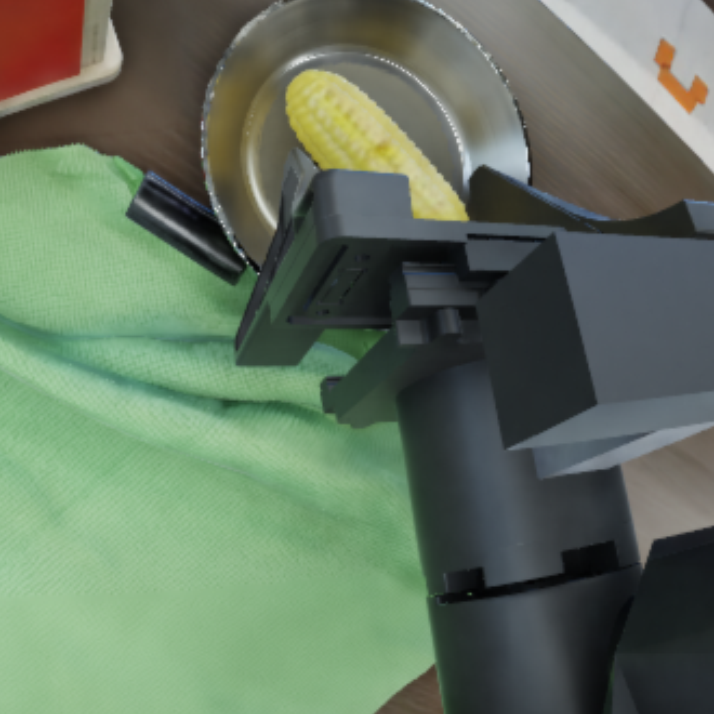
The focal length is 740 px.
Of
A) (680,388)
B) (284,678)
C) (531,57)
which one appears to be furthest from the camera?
(531,57)

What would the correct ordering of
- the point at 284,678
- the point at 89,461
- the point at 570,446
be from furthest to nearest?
1. the point at 284,678
2. the point at 89,461
3. the point at 570,446

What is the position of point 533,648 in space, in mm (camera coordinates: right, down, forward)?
(38, 66, 155)

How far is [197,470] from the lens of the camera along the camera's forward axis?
0.869 ft

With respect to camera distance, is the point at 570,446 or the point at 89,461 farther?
the point at 89,461

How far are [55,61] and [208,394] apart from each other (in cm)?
12.3

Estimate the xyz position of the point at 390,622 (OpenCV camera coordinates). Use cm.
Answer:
(1.3, 11.0, 29.3)

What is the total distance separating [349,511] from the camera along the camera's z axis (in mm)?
271

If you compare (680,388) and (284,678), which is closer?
(680,388)

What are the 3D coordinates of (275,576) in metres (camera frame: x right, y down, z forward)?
(-0.031, 0.085, 0.275)

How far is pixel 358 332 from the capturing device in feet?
0.945

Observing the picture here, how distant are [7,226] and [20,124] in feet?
0.125

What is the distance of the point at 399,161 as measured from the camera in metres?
0.258

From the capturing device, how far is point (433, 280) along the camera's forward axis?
0.154 meters

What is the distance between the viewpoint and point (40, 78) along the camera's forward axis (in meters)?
0.225

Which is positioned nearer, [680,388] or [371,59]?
[680,388]

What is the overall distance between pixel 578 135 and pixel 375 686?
0.268m

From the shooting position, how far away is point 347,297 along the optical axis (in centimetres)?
17.2

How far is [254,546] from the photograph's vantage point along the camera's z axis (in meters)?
0.272

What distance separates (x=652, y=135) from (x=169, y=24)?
0.248m

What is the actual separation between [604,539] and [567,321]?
88mm

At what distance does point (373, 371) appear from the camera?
0.616ft

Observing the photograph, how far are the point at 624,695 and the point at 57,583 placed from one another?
7.80 inches
